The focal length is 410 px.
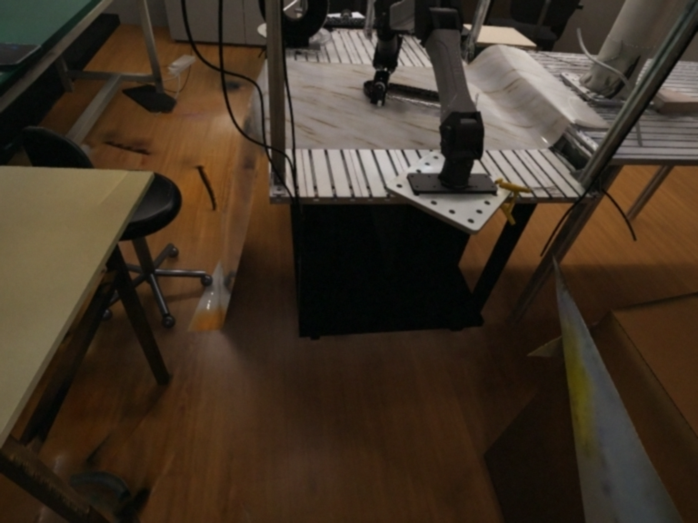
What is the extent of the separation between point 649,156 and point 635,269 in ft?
3.785

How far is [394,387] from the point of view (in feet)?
4.571

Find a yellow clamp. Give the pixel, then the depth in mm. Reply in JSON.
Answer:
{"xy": [514, 188], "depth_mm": 929}

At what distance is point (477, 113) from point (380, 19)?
0.479 m

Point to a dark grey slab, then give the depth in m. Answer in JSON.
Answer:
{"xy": [20, 52], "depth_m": 1.207}

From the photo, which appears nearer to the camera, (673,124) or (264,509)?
(264,509)

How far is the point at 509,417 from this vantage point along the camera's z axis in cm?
135.9

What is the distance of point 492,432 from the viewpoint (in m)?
1.315

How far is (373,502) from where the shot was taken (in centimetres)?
113.5

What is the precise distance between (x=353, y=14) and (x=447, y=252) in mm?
1306

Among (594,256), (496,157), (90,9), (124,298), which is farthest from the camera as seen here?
(594,256)

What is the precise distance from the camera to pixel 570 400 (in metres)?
0.840

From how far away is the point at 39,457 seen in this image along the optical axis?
1129 mm

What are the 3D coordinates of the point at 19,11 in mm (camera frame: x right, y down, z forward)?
(-1203, -915, 1500)

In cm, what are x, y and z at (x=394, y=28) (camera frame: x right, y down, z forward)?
(12.1, -61.2, 107.8)

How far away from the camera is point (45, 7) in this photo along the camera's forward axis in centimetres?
155.8

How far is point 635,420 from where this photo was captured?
0.709m

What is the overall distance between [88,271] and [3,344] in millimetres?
160

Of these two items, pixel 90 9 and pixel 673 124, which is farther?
pixel 90 9
